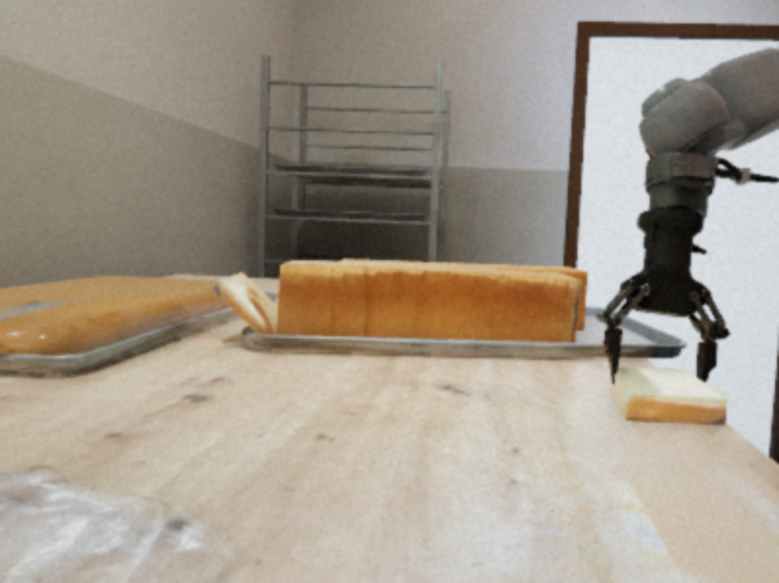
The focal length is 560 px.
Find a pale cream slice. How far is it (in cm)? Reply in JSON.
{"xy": [652, 398], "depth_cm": 53.1}
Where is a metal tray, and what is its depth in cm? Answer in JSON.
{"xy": [594, 331], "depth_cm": 99.9}
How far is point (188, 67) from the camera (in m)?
1.759
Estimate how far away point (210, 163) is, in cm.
192.4
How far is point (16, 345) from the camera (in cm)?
62.0
